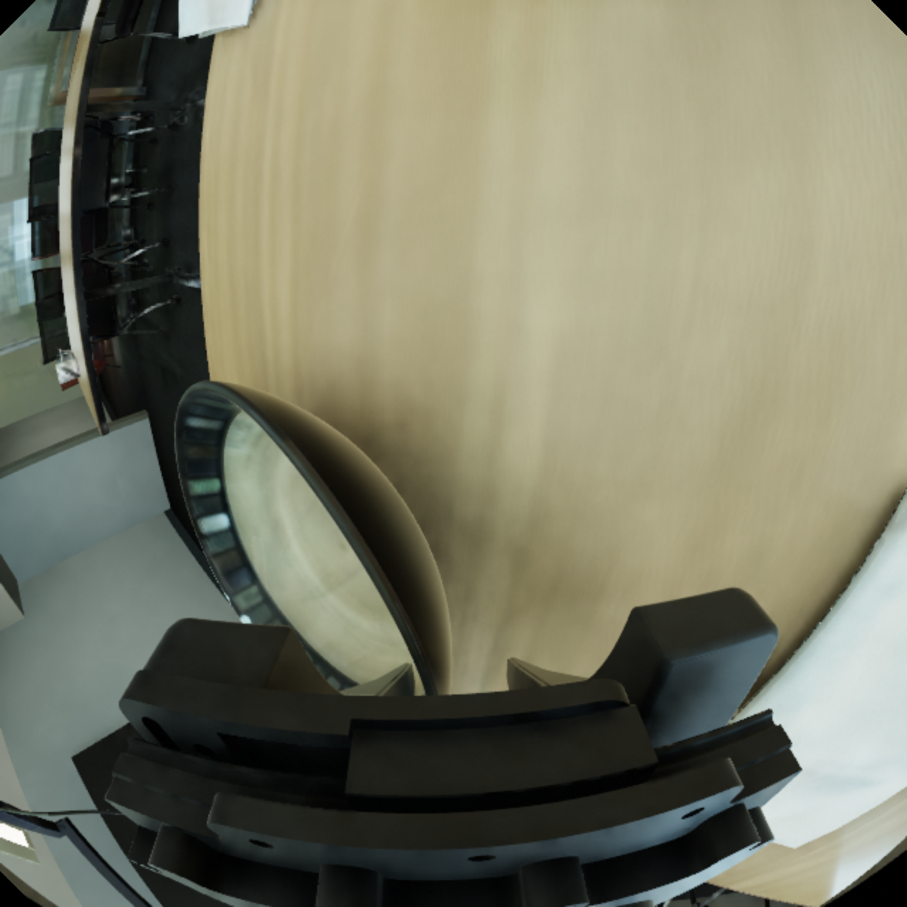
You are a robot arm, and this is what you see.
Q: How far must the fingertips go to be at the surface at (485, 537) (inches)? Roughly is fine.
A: Close to 2 inches.
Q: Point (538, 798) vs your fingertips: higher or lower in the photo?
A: Point (538, 798) is lower in the photo.
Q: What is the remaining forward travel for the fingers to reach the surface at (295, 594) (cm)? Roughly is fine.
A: Approx. 10 centimeters.
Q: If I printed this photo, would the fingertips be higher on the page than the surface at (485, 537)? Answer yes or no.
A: No.
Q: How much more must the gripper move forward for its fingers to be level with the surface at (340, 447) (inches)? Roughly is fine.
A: Something like 1 inch.
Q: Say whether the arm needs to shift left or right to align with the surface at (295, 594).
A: Left, judging by the image.
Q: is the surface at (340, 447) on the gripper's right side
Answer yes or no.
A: No.
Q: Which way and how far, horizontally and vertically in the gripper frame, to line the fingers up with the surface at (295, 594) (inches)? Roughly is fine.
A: Go 4 inches left and 2 inches down.
